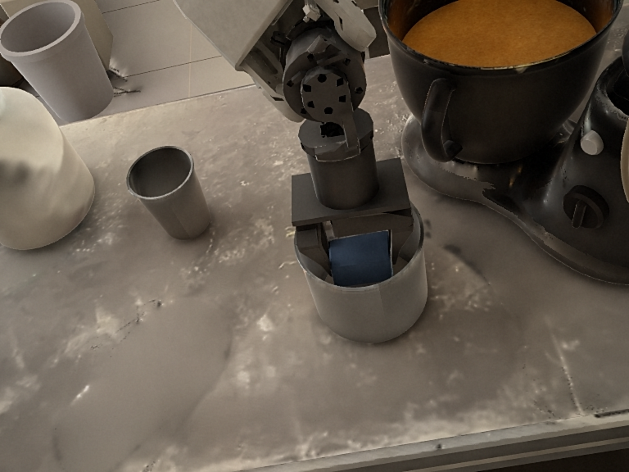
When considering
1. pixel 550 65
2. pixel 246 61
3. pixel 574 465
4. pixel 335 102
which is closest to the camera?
pixel 335 102

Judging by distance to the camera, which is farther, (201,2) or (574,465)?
(574,465)

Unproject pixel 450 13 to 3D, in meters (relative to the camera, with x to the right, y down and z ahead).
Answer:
(0.155, -0.253, 0.721)

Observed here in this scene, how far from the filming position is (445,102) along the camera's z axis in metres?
0.575

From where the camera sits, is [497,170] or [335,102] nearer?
[335,102]

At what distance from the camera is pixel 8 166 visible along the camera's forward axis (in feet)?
2.326

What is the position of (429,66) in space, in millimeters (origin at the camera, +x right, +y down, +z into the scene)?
(105, -154, 578)

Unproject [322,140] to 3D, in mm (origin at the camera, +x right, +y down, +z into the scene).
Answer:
(6, -77, 508)

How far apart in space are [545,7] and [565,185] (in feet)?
0.692

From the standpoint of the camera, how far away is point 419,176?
75.8 cm

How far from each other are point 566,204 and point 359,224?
0.216 metres

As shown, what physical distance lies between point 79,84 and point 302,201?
78.07 inches

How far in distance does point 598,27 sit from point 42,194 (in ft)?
2.119

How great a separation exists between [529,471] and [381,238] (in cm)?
55.8

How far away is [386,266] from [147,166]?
327 mm

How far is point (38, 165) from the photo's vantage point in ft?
2.413

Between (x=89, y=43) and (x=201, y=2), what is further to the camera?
(x=89, y=43)

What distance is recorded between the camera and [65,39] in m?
2.137

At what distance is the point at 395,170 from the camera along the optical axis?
1.864 feet

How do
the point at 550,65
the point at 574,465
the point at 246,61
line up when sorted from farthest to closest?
the point at 574,465, the point at 550,65, the point at 246,61

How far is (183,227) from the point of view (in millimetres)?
759

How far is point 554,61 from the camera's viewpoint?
54.3 cm

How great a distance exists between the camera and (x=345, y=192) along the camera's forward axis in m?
0.528
